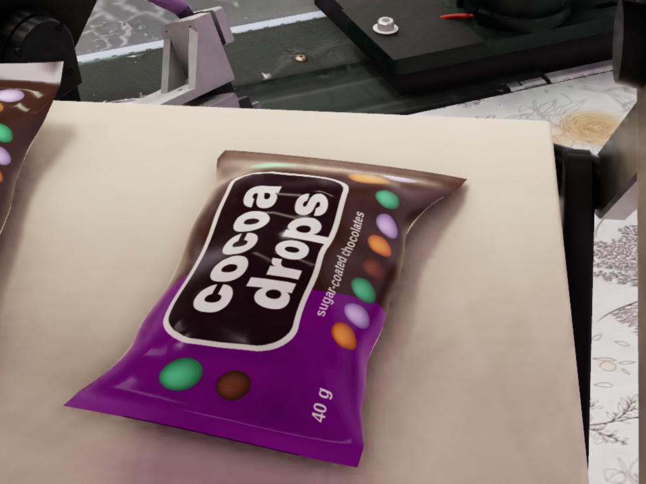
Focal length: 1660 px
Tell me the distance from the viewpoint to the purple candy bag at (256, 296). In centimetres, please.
~38.6 centimeters.
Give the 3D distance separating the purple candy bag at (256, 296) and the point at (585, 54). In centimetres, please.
~67.4 centimeters.
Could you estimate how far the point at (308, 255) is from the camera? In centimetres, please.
~39.9 centimeters.
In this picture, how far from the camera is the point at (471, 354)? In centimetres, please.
~40.1 centimeters.
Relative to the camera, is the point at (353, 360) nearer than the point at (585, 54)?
Yes.
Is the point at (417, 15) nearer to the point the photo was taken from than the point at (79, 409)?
No.
